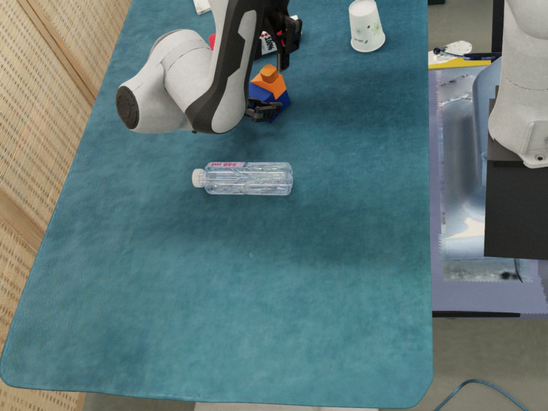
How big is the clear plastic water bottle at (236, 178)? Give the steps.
True size ≈ 17.2 cm
Edge pixels: (198, 178), (292, 178)
Apparent size = 292 - 198 = 94 px
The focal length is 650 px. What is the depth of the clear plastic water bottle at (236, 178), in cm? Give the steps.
Depth = focal length · true size / apparent size = 650 · 17.2 / 94 = 118.9 cm
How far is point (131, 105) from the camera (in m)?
1.00
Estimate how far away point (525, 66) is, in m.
0.94
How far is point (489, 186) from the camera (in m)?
1.16
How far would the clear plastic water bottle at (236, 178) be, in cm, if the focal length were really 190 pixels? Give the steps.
Depth = focal length · true size / apparent size = 190 · 17.2 / 94 = 34.8 cm
